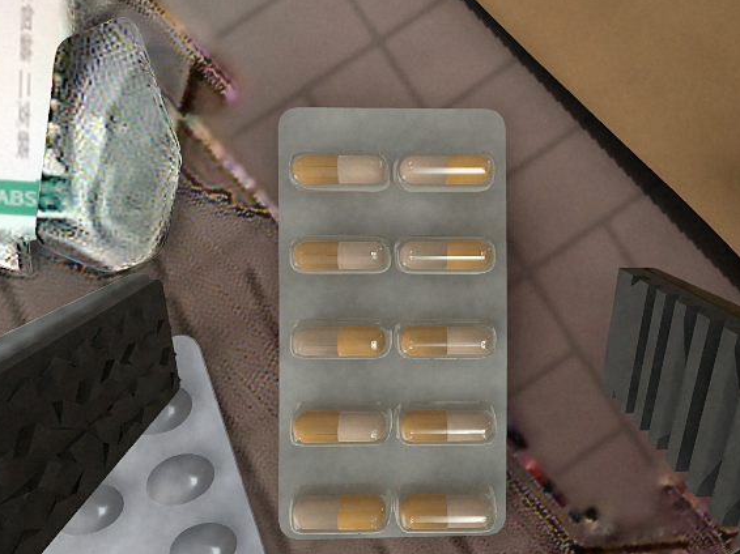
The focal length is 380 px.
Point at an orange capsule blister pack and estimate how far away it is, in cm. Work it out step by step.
Position in the image: (402, 465)
Edge pixels: (392, 108), (392, 537)
Apparent size = 537 - 108 = 429 px
Physical size ≈ 10.4 cm
Depth = focal length * physical size / apparent size = 380 * 10.4 / 429 = 9.2 cm
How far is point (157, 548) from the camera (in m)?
0.091
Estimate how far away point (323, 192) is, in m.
0.092
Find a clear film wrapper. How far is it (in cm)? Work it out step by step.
Position in the image: (107, 122)
Edge pixels: (99, 270), (127, 18)
Apparent size = sqrt((127 - 99)^2 + (270 - 18)^2) = 254 px
Physical size ≈ 5.9 cm
Depth = focal length * physical size / apparent size = 380 * 5.9 / 254 = 8.8 cm
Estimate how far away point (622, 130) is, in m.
0.088
